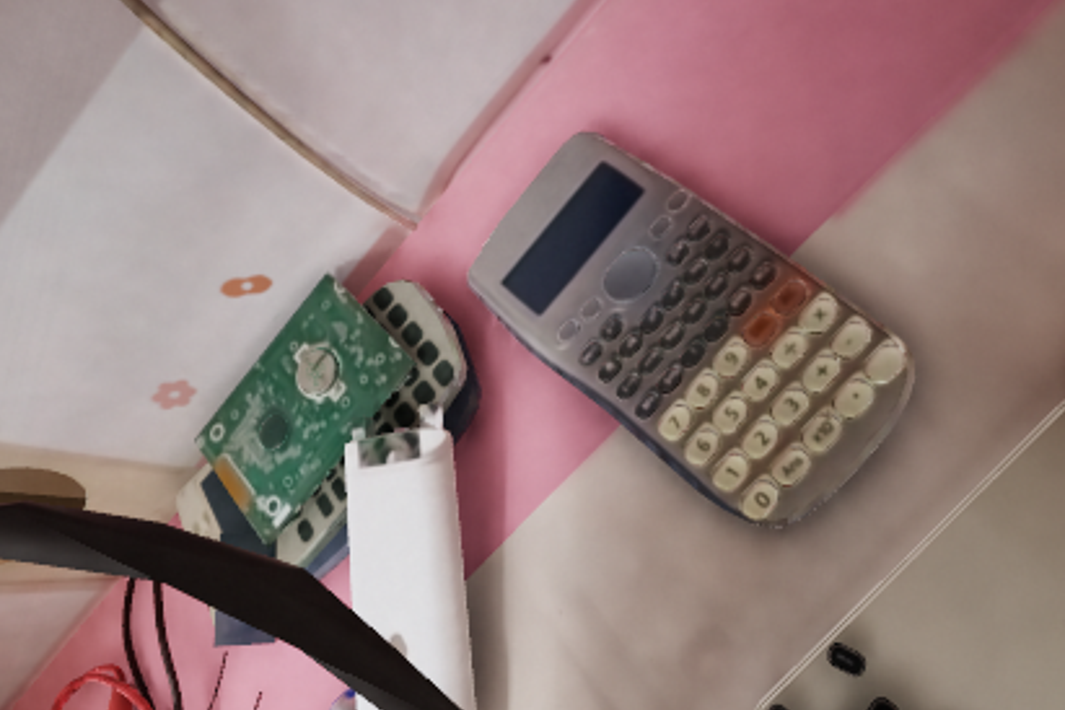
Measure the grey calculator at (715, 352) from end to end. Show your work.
Physical span ≈ 15.6 cm
Edge pixels: (513, 206), (863, 460)
Apparent span = √((863 - 513)² + (460 - 206)²) = 432 px
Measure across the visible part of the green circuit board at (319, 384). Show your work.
Physical span ≈ 9.5 cm
Edge pixels: (231, 497), (372, 318)
Apparent span = √((372 - 231)² + (497 - 318)²) = 228 px
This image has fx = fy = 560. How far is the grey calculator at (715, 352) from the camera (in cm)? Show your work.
Distance = focal length × physical span / apparent span = 560 × 15.6 / 432 = 20.2 cm
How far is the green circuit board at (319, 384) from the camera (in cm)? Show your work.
Distance = focal length × physical span / apparent span = 560 × 9.5 / 228 = 23.3 cm
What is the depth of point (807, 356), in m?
0.17
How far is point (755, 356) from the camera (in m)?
0.18
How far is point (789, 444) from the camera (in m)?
0.17
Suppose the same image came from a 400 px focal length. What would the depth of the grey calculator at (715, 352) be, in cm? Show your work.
Distance = focal length × physical span / apparent span = 400 × 15.6 / 432 = 14.4 cm
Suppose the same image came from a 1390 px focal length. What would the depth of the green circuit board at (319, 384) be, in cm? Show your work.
Distance = focal length × physical span / apparent span = 1390 × 9.5 / 228 = 57.9 cm
